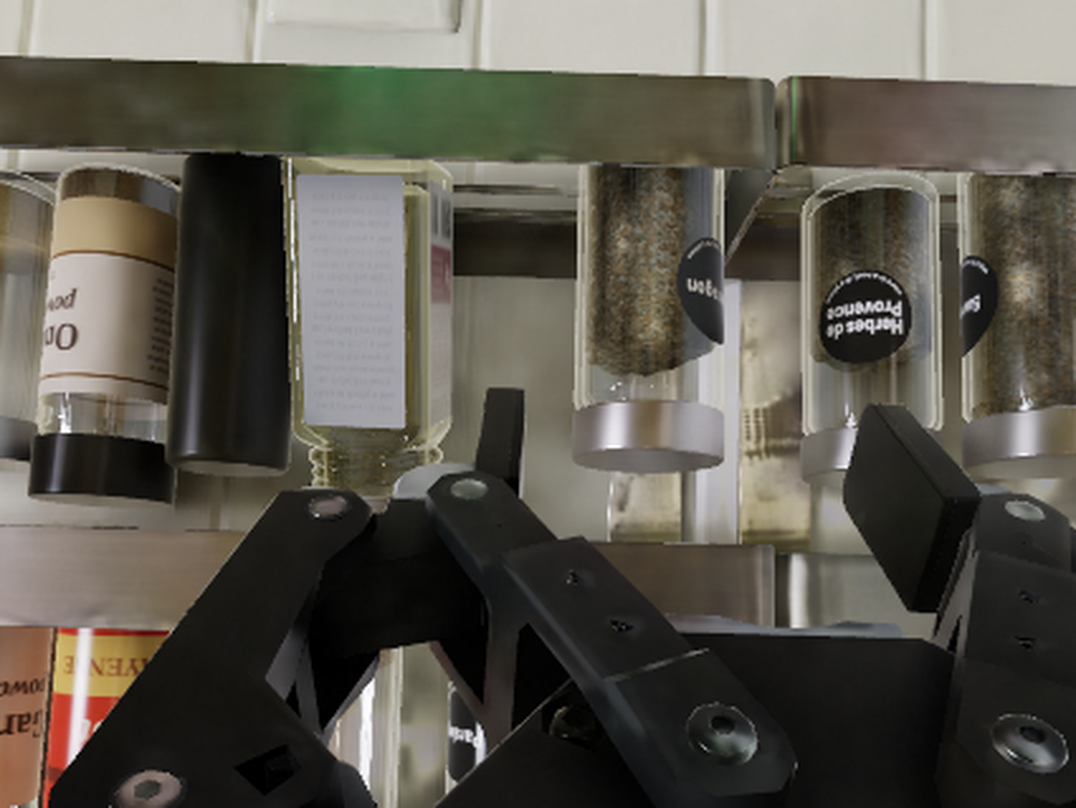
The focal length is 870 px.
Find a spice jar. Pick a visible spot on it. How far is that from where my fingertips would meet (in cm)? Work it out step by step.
Where the fingertips would meet: pixel (684, 429), depth ≈ 17.1 cm
Spice jar: pixel (1039, 426), depth ≈ 22.8 cm
Forward = object depth − fingertip depth = 22.8 − 17.1 = 5.7 cm
Right of the fingertips ≈ 10.3 cm
Down from the fingertips ≈ -0.6 cm
Straight-line distance = √(forward² + right² + down²) = √(5.7² + 10.3² + (-0.6)²) = 11.8 cm
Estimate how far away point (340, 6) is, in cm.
32.0
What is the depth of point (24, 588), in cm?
21.6
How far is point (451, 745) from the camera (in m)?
0.26
